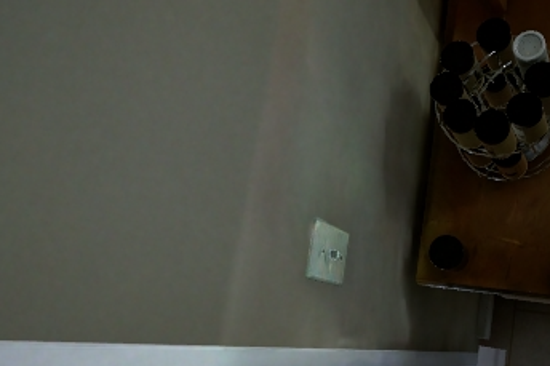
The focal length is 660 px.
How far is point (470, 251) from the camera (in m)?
1.067
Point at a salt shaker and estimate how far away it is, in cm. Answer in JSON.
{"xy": [530, 45], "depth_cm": 85.1}
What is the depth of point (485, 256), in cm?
105.6
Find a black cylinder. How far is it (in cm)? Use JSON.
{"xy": [445, 258], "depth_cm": 103.3}
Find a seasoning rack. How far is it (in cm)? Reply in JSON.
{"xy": [539, 146], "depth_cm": 104.1}
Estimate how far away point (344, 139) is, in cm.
81.9
